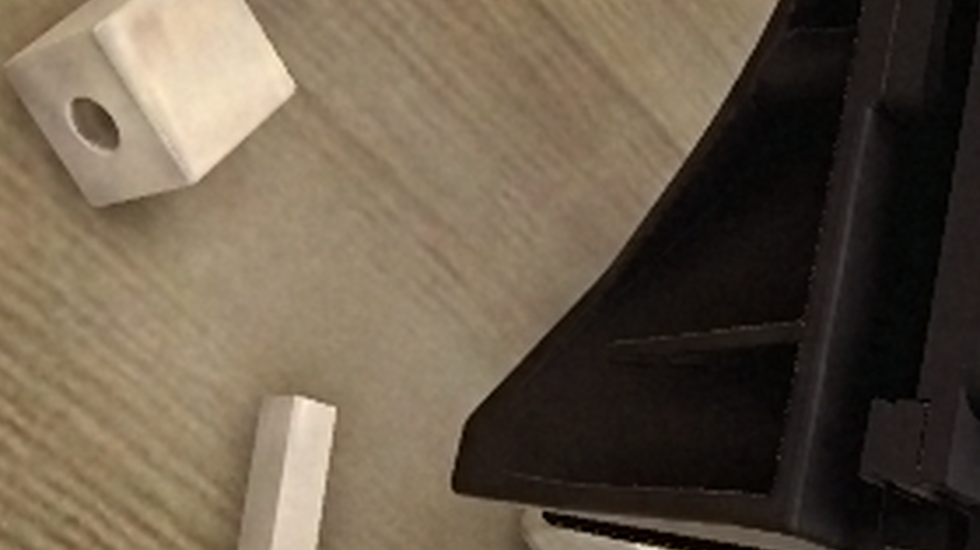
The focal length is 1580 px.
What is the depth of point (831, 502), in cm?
18.2
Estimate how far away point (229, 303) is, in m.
0.289
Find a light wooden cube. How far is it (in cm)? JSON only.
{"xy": [201, 78], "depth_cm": 25.3}
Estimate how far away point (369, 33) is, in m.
0.323
